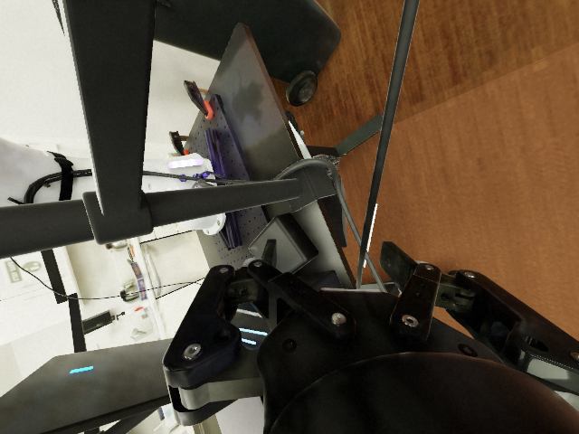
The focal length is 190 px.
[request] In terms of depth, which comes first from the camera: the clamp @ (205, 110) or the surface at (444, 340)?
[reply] The closer one is the surface at (444, 340).
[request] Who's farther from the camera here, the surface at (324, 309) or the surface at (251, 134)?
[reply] The surface at (251, 134) is the farther one.
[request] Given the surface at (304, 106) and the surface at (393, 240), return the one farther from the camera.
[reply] That's the surface at (304, 106).
